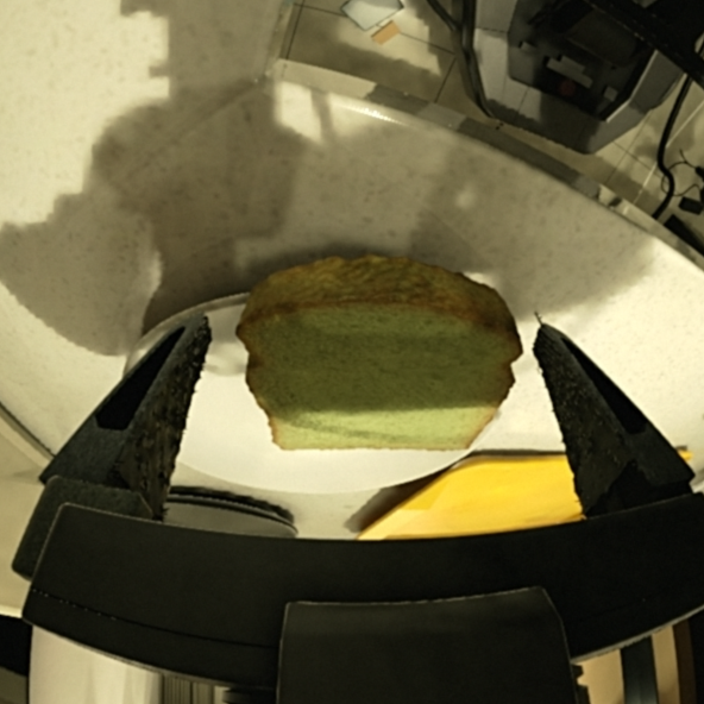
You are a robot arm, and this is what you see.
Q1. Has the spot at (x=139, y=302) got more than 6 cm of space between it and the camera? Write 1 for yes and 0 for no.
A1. 1

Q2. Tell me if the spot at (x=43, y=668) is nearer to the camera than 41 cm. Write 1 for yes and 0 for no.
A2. 0

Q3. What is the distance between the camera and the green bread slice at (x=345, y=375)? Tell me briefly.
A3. Close to 13.6 cm.

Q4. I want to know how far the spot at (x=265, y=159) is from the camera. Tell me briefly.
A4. Maybe 10.8 cm.

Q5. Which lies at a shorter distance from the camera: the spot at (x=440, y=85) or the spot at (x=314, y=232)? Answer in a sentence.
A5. It looks like the spot at (x=314, y=232) is nearer.

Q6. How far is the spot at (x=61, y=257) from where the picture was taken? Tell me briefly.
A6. 12.8 cm or so.

